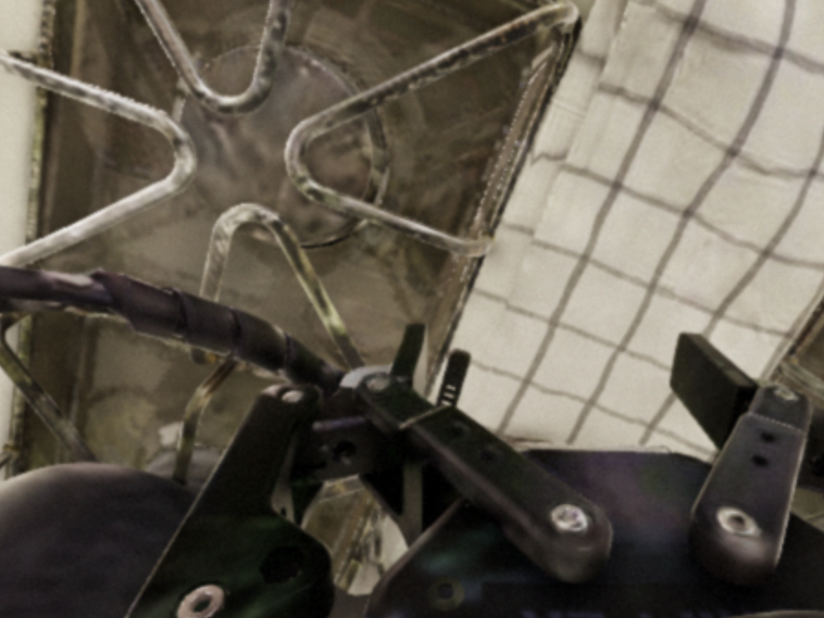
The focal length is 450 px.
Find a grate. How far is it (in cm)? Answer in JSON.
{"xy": [520, 28], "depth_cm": 16.6}
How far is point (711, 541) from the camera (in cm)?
6.6
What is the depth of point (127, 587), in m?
0.18
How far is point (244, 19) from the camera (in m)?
0.22
